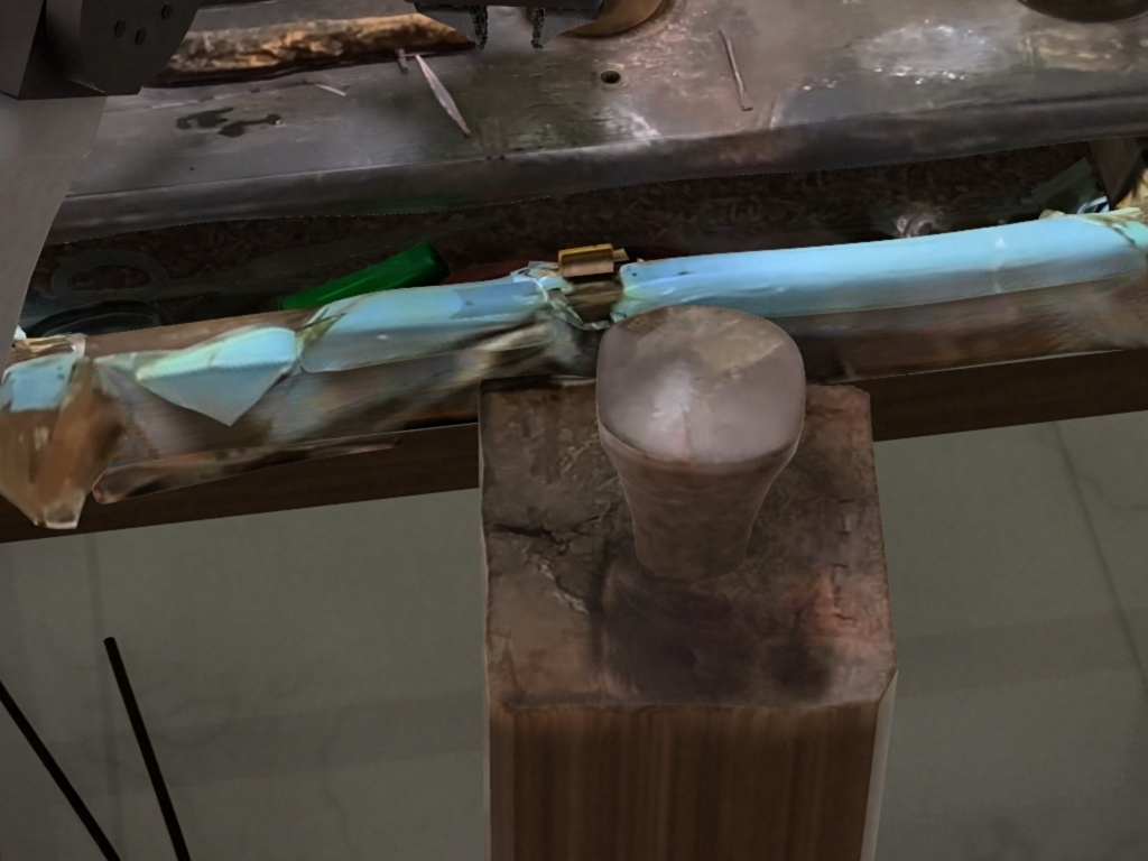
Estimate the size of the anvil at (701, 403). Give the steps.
Physical span: about 10.1 cm
Endpoints: (701, 304), (701, 579)
Span in the image = 579 - 304 = 275 px
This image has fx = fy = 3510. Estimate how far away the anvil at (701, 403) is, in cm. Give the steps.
Distance = focal length * physical span / span in the image = 3510 * 10.1 / 275 = 128.9 cm
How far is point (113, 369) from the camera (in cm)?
130.9
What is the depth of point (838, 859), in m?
1.309
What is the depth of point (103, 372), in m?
1.311
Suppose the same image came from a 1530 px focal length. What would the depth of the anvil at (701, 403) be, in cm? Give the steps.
Distance = focal length * physical span / span in the image = 1530 * 10.1 / 275 = 56.2 cm
